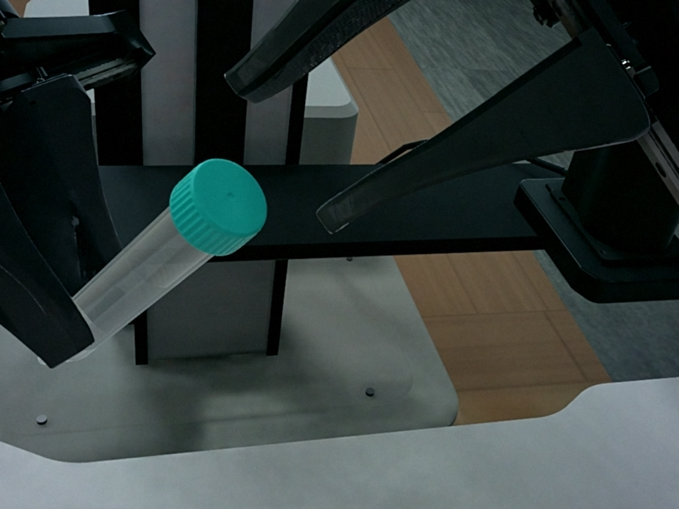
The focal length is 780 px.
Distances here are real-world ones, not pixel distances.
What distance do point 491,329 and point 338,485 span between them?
1352 millimetres

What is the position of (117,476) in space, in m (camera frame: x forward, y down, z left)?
(0.442, 0.126, 0.126)

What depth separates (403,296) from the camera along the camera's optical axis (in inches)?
36.38

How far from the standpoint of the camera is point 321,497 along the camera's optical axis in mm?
449

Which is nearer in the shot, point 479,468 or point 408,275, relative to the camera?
point 479,468

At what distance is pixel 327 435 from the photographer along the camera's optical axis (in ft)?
2.421

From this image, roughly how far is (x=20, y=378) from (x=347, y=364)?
12.72 inches

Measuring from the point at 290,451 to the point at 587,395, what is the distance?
8.55 inches

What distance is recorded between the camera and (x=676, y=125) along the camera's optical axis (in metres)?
0.181

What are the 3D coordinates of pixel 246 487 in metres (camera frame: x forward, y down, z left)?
(0.448, 0.134, 0.054)

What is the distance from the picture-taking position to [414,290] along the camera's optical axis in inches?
72.57

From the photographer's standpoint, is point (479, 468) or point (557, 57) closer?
point (557, 57)

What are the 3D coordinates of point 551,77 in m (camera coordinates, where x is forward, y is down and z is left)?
(0.162, -0.037, -0.044)

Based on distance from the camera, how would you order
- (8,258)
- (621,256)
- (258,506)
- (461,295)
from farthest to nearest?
(461,295) > (621,256) > (258,506) > (8,258)

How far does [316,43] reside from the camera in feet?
0.599

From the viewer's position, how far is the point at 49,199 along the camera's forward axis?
23.5cm

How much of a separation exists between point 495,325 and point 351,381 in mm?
1038

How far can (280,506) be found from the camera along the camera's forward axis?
0.440m

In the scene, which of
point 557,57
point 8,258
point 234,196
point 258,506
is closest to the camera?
point 557,57

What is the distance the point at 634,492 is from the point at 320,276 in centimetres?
51.2

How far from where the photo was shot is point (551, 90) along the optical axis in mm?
163

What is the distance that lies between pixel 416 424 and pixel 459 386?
862 millimetres

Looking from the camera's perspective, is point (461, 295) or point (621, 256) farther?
point (461, 295)
